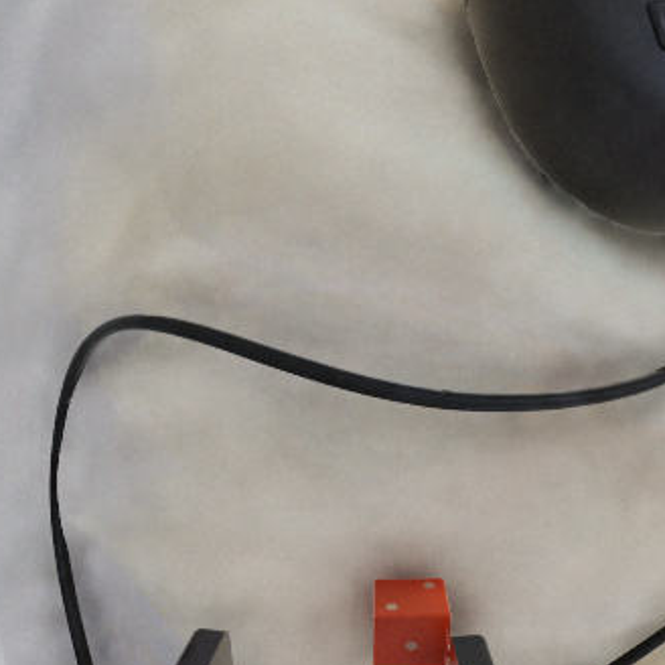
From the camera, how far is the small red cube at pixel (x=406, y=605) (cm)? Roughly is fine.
11 centimetres
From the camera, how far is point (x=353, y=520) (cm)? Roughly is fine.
12 centimetres
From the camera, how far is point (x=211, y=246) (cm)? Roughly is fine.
11 centimetres
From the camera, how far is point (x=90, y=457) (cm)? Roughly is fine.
13 centimetres
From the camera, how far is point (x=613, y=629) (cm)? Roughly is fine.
12 centimetres
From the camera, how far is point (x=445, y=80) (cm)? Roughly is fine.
11 centimetres
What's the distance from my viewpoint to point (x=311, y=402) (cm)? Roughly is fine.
12 centimetres
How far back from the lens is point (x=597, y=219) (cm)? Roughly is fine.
11 centimetres
